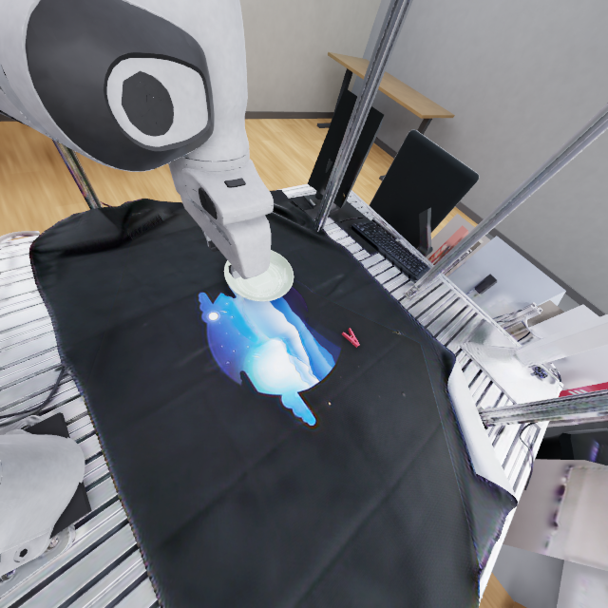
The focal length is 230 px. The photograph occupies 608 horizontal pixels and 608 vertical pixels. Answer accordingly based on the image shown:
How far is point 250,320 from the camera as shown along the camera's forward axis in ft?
2.027

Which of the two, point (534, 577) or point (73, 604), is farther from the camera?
point (534, 577)

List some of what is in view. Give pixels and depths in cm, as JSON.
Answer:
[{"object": "black keyboard", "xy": [367, 228], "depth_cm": 95.1}]

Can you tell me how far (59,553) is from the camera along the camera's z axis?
333 millimetres

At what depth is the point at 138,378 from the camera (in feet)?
1.588

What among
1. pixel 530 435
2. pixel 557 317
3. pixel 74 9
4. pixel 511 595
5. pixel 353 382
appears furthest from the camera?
pixel 511 595

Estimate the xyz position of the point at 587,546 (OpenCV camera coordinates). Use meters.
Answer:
(0.771, 0.660, 0.629)

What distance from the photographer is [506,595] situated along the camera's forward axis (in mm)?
1039

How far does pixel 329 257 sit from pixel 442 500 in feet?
2.312

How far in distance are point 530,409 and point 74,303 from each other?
1041 millimetres

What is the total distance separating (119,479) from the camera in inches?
15.67

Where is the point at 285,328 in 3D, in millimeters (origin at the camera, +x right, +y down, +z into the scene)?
(-51, 66, 632)

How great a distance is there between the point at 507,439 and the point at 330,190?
87.5cm

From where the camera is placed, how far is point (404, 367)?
66.0cm

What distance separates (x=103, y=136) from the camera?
0.143 m

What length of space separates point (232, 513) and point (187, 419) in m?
0.185

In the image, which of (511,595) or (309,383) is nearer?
(309,383)

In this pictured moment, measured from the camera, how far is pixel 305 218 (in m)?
0.893
